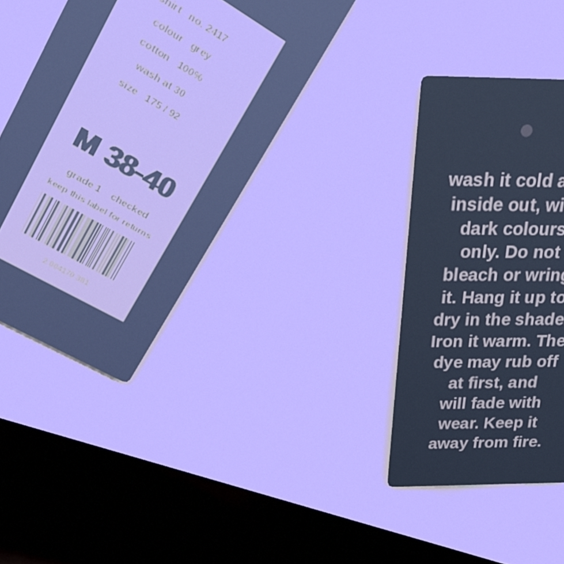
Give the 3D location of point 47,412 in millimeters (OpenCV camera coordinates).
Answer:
(-67, 37, 195)

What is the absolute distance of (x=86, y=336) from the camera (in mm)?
186

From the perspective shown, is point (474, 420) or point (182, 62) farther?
point (474, 420)

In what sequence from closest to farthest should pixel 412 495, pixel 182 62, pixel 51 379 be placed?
pixel 182 62 < pixel 51 379 < pixel 412 495

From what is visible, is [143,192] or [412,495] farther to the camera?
[412,495]

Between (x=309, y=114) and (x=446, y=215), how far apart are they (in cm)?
4.6

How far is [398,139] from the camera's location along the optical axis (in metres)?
0.180

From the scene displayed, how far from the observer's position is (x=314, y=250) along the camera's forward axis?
0.187m

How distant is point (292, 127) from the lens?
0.580 feet

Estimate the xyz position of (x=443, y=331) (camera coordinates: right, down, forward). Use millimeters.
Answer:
(46, 14, 194)

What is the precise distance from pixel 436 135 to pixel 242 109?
51 millimetres

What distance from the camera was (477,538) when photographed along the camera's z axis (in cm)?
22.0

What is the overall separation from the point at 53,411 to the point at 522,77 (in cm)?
15.7

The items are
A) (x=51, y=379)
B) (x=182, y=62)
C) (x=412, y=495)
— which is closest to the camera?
(x=182, y=62)

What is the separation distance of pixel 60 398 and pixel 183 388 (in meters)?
0.035

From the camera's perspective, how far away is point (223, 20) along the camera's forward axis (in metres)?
0.165

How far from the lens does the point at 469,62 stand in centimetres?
17.5

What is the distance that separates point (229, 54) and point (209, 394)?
0.306 ft

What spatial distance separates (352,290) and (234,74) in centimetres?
6.6

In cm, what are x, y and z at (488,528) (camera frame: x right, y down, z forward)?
(6.6, 7.9, 21.9)

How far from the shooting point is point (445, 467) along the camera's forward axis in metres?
0.207

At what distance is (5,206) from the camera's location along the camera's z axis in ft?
0.570
